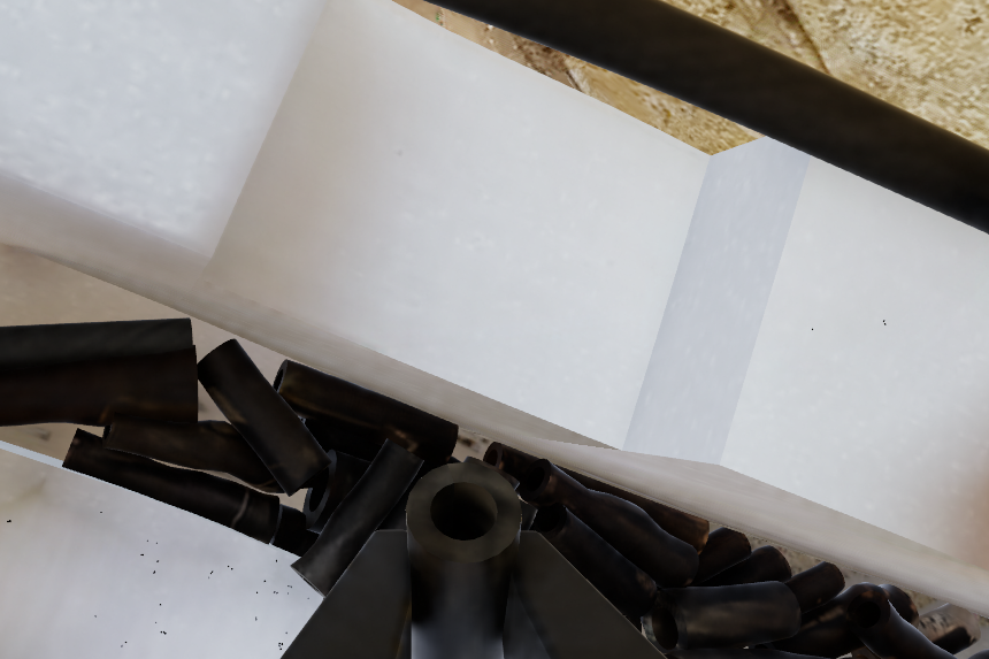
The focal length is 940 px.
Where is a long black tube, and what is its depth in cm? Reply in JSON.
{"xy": [650, 43], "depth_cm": 12.8}
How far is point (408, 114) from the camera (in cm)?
15.7
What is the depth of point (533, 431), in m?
0.18
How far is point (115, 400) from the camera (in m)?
0.22
